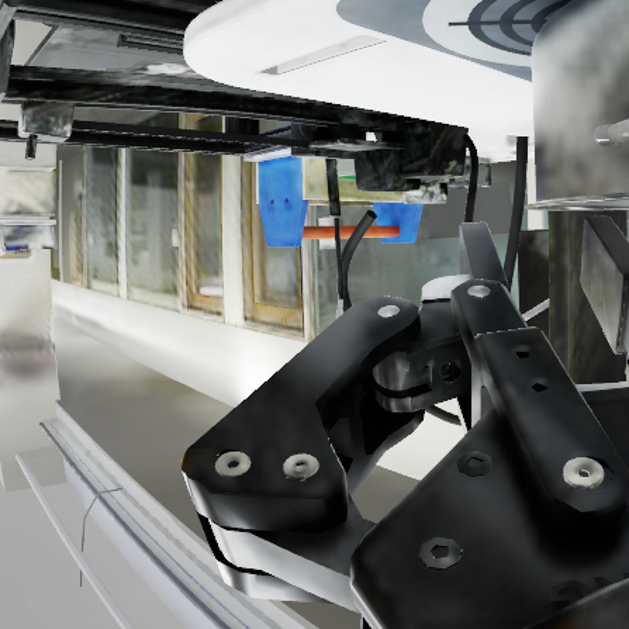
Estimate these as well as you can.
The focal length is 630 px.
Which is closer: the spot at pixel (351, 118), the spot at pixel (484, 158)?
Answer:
the spot at pixel (351, 118)
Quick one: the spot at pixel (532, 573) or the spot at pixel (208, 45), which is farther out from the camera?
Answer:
the spot at pixel (208, 45)
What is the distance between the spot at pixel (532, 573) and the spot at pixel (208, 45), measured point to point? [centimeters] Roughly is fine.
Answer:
around 18 cm
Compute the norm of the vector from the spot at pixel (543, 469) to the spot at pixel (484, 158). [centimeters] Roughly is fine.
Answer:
around 85 cm
